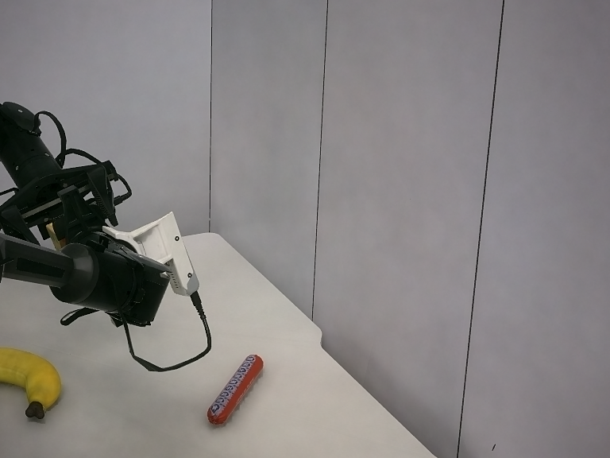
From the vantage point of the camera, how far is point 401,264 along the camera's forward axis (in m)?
1.783

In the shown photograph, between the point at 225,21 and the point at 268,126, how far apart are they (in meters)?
0.208

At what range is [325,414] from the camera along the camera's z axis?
1.807 m

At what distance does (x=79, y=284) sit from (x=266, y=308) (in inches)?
33.96

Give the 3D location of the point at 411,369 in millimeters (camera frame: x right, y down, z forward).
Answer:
(143, 190, 1805)

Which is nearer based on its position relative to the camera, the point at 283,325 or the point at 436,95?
the point at 436,95

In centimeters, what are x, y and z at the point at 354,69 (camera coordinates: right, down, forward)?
(6.7, -21.6, 181.1)

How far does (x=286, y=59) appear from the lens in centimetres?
198.9

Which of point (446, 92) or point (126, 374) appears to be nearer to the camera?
point (446, 92)

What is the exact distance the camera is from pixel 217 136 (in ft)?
7.442

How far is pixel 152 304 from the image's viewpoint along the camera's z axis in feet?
4.305

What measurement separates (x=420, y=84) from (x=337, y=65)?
212 millimetres

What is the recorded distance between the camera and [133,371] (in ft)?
6.209

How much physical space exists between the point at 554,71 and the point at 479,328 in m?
0.363

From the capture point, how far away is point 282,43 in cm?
199.2

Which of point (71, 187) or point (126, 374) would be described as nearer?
point (71, 187)

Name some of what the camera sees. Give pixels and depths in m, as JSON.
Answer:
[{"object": "red wrapped sausage stick", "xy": [229, 397], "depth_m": 1.788}, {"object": "yellow plush banana", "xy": [40, 386], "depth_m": 1.785}]

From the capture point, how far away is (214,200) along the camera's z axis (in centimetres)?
232.6
